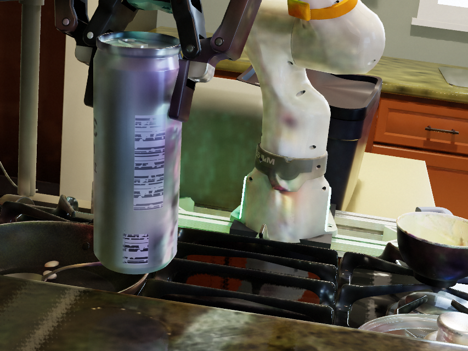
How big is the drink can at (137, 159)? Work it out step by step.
Actual size: about 16.1 cm
Endpoints: (137, 31), (137, 274)
Size in pixels = 274 - 31 = 243 px
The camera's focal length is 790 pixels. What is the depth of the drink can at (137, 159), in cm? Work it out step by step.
Distance = focal length * actual size / size in pixels = 790 * 16.1 / 243 = 52.3 cm
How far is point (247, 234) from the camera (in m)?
1.31
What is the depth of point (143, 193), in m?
0.51
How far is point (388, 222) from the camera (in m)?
1.48
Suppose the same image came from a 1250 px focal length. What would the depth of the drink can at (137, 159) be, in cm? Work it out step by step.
Distance = focal length * actual size / size in pixels = 1250 * 16.1 / 243 = 82.8 cm
